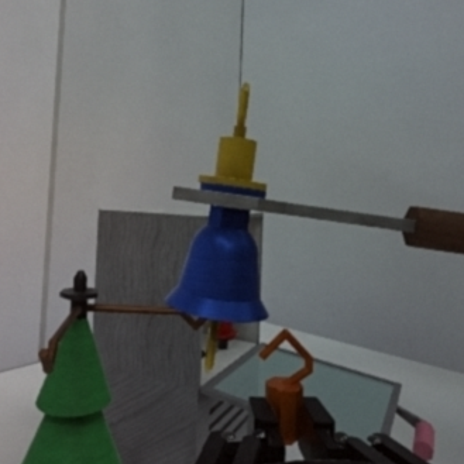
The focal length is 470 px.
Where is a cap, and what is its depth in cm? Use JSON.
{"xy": [232, 172], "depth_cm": 18.4}
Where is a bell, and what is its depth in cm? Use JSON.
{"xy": [216, 268], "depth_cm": 17.4}
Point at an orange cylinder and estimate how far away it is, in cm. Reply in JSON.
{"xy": [287, 388], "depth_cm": 16.9}
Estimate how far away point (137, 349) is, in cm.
38.3
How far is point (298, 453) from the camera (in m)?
0.428
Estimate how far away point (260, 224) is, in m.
0.476
